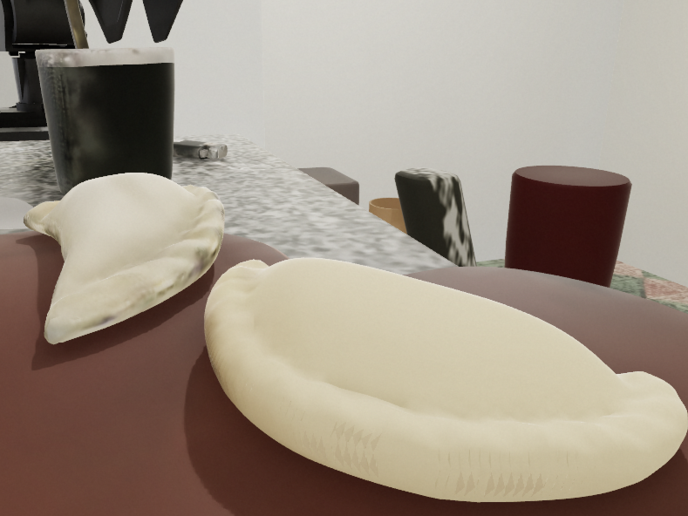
longest dimension the empanada located at x=540, y=430
Round it. Tell me briefly.
Estimated 0.08 m.
For this image, determine the depth of the uncooked empanada located at x=118, y=236. Round it. Answer in a sentence.
The camera is 0.15 m from the uncooked empanada located at x=118, y=236.
what is distance of the empanada located at x=540, y=430 to the camera
Round it. Tell me briefly.
Estimated at 0.08 m.
